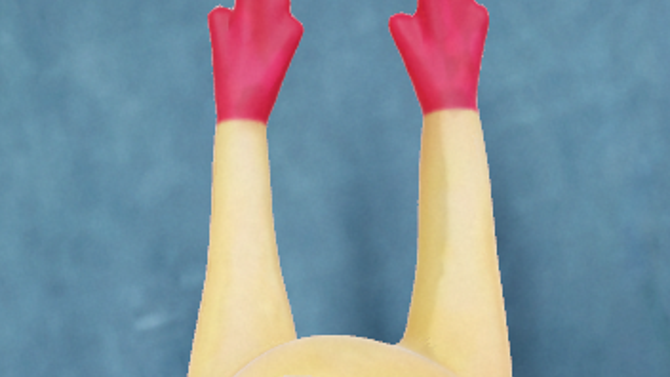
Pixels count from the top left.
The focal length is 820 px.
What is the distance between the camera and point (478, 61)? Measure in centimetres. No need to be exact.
18 cm
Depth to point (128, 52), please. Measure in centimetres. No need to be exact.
30 cm
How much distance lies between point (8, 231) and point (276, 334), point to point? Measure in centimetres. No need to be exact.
17 cm
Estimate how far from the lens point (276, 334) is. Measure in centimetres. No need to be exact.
17 cm
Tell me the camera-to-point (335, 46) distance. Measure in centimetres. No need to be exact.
30 cm
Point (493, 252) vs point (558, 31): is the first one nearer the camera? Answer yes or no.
yes
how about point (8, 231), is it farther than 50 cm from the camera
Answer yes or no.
no
